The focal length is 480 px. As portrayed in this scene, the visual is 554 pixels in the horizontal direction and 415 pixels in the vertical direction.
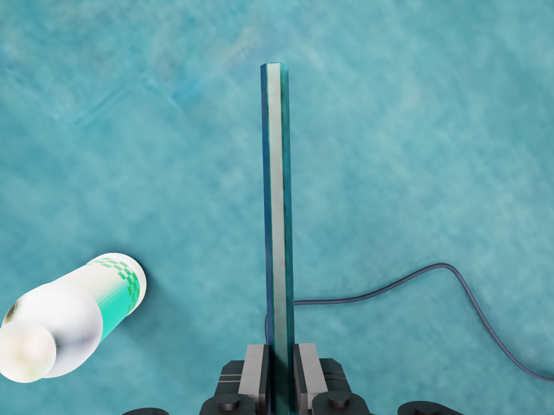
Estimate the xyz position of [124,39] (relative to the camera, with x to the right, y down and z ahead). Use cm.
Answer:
(-9.0, -10.0, 28.4)

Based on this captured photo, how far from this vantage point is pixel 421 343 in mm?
299

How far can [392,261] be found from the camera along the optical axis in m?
0.29

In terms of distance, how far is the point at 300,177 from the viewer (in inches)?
11.45

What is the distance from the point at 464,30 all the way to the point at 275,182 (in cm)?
20.6

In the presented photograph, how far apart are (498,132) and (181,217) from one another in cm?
19.8

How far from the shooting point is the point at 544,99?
0.946ft

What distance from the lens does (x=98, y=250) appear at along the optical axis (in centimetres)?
29.3

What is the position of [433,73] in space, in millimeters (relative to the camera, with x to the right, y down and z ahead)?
(93, -80, 287)

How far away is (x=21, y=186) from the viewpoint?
11.43 inches

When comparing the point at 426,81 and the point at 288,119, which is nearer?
the point at 288,119

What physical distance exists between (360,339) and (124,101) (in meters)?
0.20

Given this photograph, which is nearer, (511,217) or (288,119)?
(288,119)

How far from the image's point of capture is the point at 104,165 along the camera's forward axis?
0.29m

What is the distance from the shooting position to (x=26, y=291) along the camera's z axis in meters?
0.29

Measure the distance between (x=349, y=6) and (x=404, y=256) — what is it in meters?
0.15

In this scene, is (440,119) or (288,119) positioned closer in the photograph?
(288,119)

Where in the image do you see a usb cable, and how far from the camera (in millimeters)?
(405, 278), 293 millimeters
